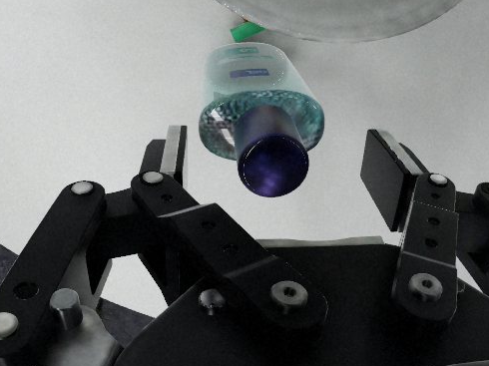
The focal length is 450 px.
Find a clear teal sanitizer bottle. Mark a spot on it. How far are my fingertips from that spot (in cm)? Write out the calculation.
Where the fingertips would meet: at (274, 144), depth ≈ 17.0 cm
Clear teal sanitizer bottle: at (235, 68), depth ≈ 19.2 cm
Ahead = object depth − fingertip depth = 19.2 − 17.0 = 2.2 cm
Right of the fingertips ≈ -1.3 cm
Down from the fingertips ≈ -3.3 cm
Straight-line distance = √(ahead² + right² + down²) = √(2.2² + (-1.3)² + (-3.3)²) = 4.2 cm
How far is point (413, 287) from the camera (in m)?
0.07
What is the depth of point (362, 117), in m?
0.25
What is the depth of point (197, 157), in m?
0.27
